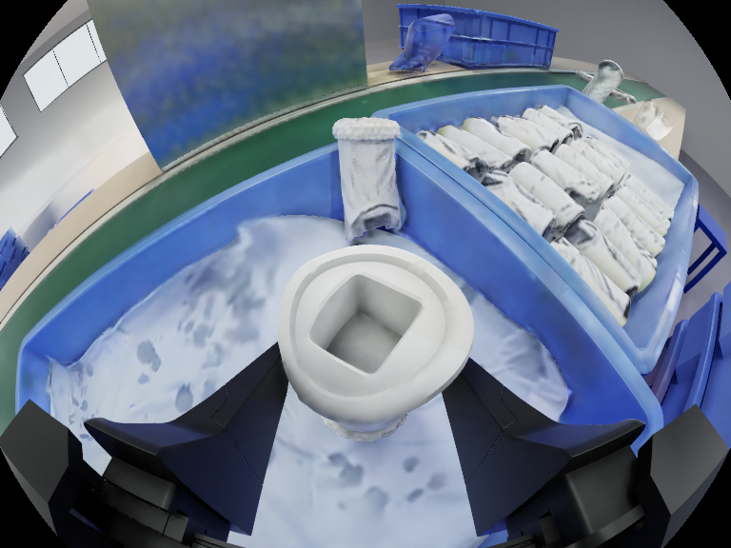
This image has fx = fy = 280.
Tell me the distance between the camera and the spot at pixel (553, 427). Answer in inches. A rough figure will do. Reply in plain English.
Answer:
Relative to the camera, the spot at pixel (553, 427) sits at a depth of 2 inches.
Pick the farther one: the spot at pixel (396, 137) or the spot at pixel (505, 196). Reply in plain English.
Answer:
Of the spot at pixel (396, 137) and the spot at pixel (505, 196), the camera is farther from the spot at pixel (505, 196).
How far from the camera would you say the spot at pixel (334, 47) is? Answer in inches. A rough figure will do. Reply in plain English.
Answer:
The z-distance from the camera to the spot at pixel (334, 47) is 21 inches.
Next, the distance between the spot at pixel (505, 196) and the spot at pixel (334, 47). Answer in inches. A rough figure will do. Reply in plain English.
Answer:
In the real scene, the spot at pixel (505, 196) and the spot at pixel (334, 47) are separated by 24 inches, point to point.
